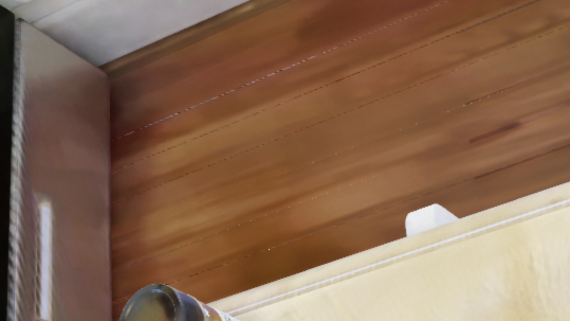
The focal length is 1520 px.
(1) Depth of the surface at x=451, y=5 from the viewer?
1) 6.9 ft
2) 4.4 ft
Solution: 1
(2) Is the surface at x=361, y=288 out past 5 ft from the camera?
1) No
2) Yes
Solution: 1
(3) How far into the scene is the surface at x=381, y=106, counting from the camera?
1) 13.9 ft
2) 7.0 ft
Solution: 2
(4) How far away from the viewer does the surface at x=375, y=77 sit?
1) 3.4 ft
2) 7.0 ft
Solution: 2
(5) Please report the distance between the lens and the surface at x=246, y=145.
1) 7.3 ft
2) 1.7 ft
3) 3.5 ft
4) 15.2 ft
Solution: 1
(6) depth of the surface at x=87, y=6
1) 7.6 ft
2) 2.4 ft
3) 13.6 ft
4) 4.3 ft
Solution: 1
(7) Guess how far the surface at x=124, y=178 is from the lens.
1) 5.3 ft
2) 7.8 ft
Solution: 2
